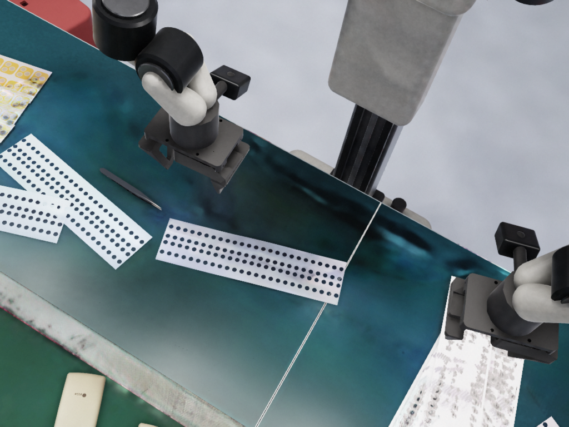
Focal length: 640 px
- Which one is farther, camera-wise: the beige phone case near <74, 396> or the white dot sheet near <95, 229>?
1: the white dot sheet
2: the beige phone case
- 1
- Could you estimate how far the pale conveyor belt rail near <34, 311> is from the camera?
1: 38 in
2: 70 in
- 1
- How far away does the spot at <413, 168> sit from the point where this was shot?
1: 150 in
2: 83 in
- 2
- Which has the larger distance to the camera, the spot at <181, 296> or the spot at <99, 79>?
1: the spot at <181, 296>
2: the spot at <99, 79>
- 2
